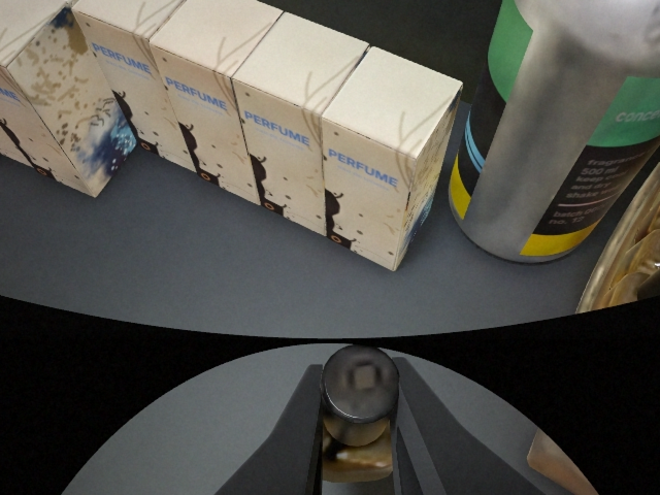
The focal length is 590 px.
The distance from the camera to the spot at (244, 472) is 8.6 cm.
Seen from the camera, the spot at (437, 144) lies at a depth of 21.8 cm.
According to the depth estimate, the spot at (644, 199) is 23.8 cm from the camera.
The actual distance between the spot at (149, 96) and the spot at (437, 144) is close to 12.8 cm.
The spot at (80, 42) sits 24.5 cm from the camera.
